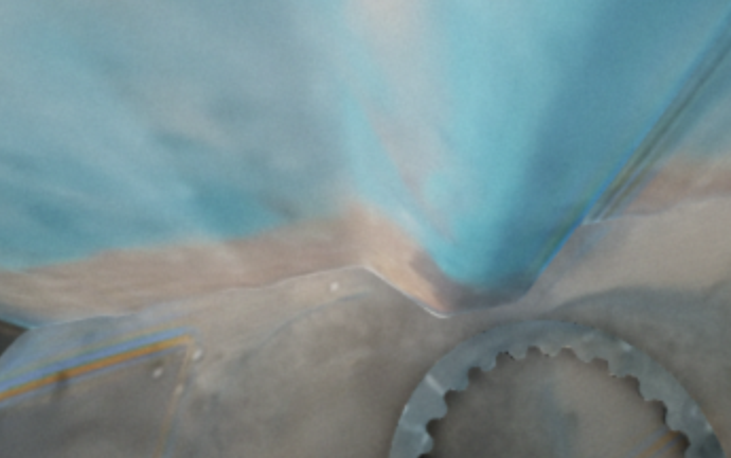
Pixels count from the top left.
For this image, is point <107, 425> less than 9.1 inches away from the camera? Return a boolean.

true

For this image, is point <604, 24> less than 1 inch away from the camera? Return a boolean.

false

For this image, is point <272, 236> less than 3 inches away from the camera? Return a boolean.

false

For this image, is point <5, 206> less than 6.5 inches away from the camera? Return a boolean.

true

For this image, is point <551, 68> less than 3.2 inches away from the camera? Return a boolean.

true

